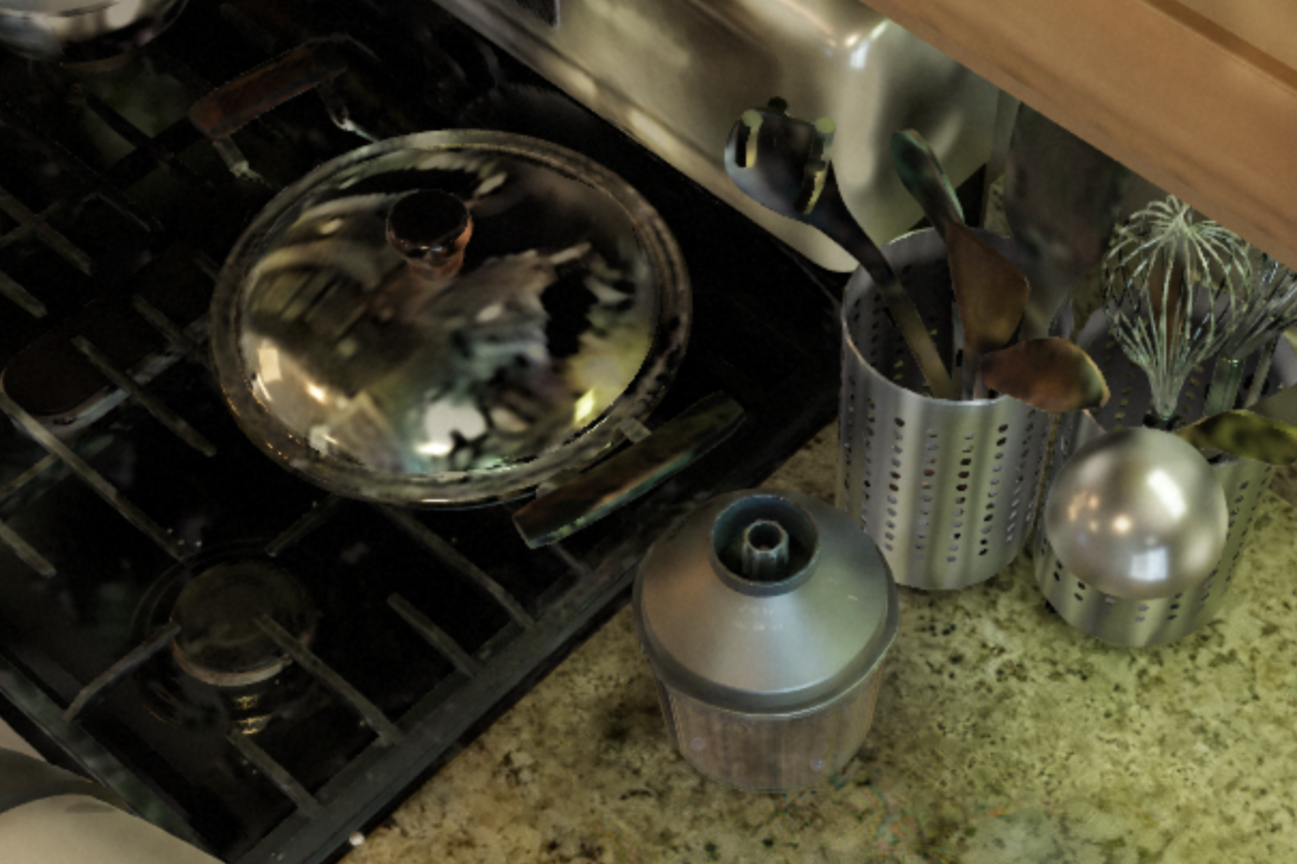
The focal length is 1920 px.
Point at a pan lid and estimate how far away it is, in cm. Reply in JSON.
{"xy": [406, 380], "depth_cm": 104.4}
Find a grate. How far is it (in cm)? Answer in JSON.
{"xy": [543, 635], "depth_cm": 108.8}
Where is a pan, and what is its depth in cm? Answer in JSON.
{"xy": [579, 509], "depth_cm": 99.9}
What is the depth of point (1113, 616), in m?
1.09
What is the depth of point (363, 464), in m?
1.04
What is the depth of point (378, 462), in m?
1.04
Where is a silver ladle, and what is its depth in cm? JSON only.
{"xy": [1122, 496], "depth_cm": 88.0}
